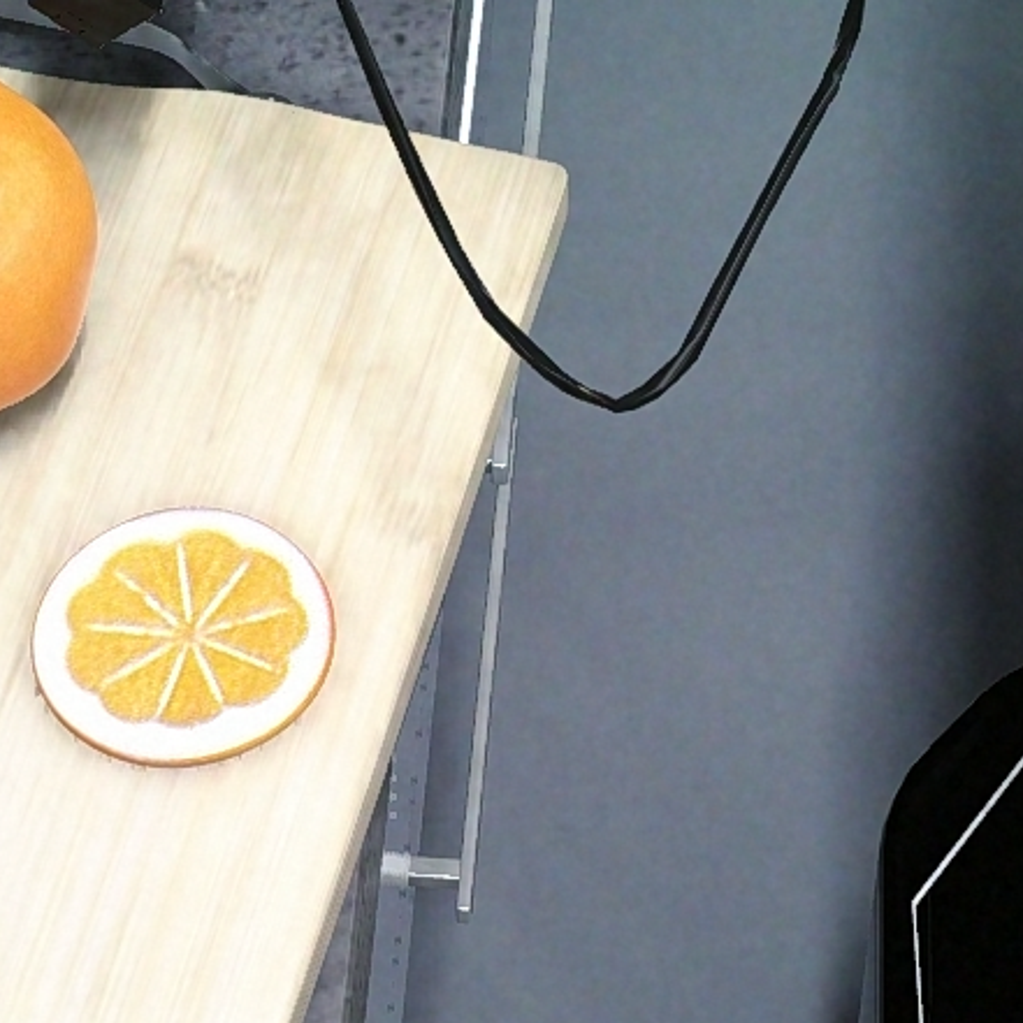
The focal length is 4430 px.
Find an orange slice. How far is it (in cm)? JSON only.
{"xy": [216, 650], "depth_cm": 84.0}
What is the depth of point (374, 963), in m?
1.126
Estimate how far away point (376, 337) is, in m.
0.884
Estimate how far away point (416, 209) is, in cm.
90.2
